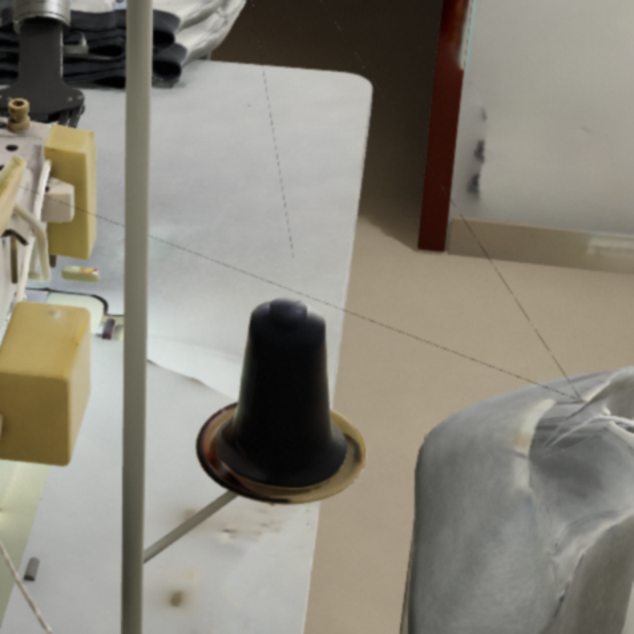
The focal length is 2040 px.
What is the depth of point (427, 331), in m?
3.349
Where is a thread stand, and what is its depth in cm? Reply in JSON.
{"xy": [136, 81], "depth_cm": 121.4}
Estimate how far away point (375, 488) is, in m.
3.013
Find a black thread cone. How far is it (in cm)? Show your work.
Location: (275, 447)
Endpoints: (269, 486), (319, 312)
Size in the image = √((319 − 269)² + (486 − 312)²) = 181 px
Real size ≈ 13.5 cm
Depth = focal length × real size / size in the image = 2040 × 13.5 / 181 = 152.2 cm
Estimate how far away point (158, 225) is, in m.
2.113
